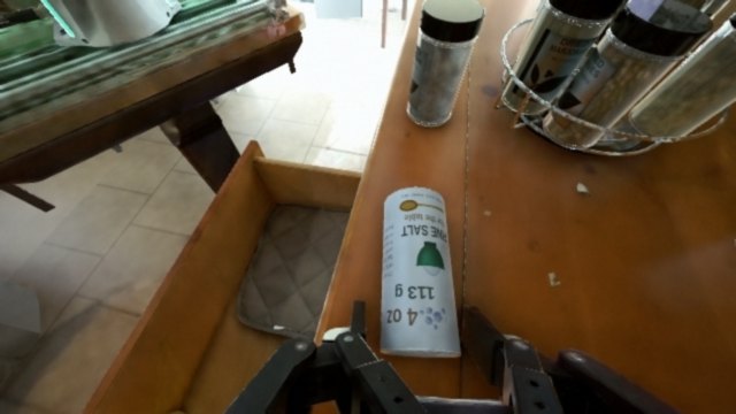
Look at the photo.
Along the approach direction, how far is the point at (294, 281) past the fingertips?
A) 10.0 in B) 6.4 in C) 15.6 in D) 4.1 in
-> A
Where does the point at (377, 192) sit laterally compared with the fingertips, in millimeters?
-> Left by 18 mm
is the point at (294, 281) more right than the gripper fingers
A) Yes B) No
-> B
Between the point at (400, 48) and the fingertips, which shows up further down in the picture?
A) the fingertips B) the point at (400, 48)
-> A
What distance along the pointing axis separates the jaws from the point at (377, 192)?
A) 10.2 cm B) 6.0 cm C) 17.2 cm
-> B
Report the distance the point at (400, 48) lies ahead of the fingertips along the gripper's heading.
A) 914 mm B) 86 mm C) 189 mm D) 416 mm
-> C
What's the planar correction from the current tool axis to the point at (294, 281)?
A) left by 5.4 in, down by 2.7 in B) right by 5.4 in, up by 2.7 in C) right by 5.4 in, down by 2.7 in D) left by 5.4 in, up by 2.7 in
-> A
